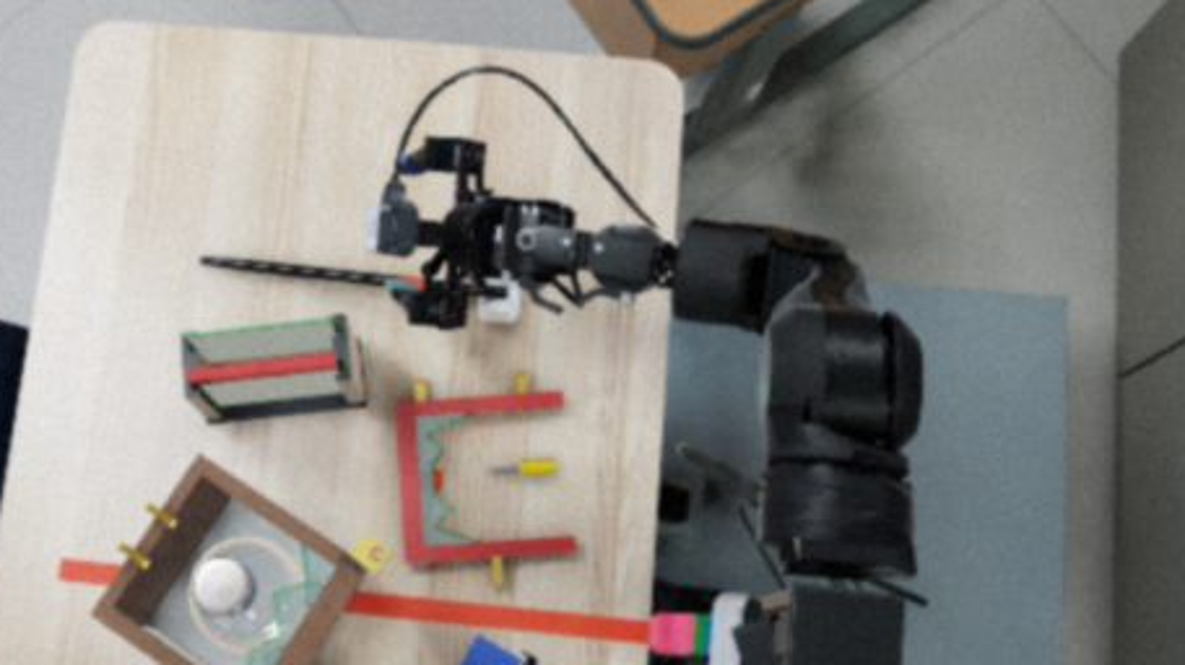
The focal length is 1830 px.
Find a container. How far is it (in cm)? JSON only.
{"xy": [216, 596], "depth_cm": 144.7}
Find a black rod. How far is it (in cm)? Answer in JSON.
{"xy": [336, 276], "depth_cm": 171.7}
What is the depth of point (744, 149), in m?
2.500
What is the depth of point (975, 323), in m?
2.185
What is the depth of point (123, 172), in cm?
178.2
